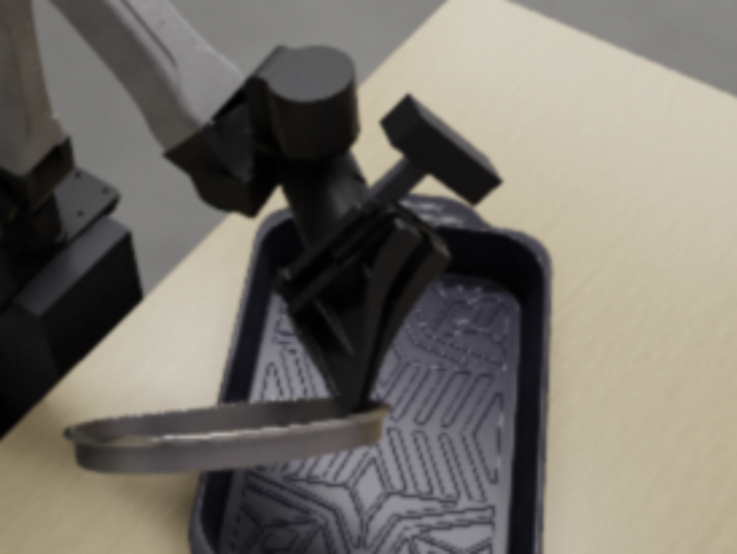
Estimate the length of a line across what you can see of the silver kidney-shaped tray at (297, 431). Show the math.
Physical span: about 17.5 cm
Edges: (75, 453), (384, 418)
Span in pixels = sqrt((384 - 75)^2 + (453 - 418)^2) = 311 px
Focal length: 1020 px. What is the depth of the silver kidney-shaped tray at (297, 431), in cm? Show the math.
Depth = focal length * physical span / span in pixels = 1020 * 17.5 / 311 = 57.4 cm
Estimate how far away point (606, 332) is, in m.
0.975
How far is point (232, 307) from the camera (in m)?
1.004
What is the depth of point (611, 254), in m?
1.024
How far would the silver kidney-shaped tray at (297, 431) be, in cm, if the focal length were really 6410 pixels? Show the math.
Depth = focal length * physical span / span in pixels = 6410 * 17.5 / 311 = 360.7 cm
